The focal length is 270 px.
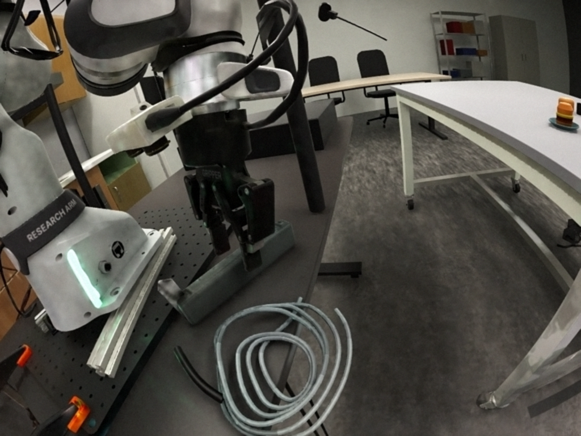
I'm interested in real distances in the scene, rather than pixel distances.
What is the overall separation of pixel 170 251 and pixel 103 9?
0.363m

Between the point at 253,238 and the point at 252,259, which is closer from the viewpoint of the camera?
the point at 253,238

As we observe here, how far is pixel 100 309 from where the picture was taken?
25.3 centimetres

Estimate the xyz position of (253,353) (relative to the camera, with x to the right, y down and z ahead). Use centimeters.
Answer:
(-3.6, 13.2, 23.8)

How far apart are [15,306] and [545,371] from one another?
48.15 inches

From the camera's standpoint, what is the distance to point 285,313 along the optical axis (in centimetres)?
25.5

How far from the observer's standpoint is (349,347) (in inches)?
8.79

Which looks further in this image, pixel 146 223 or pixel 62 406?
pixel 146 223

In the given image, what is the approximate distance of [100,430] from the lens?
0.521 feet

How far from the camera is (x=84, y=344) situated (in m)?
0.258

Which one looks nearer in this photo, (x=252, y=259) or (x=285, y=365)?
(x=285, y=365)

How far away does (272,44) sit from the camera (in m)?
0.110

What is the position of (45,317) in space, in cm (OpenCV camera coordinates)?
(-38.8, 15.8, 28.1)

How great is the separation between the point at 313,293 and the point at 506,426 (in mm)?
1038

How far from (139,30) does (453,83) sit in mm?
1619

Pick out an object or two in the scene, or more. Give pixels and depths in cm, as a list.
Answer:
- grey-green bar [213,284]: 28.5 cm
- coiled cord [231,416]: 17.4 cm

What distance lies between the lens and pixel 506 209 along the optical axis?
112.1 cm

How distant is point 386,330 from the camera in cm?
99.2
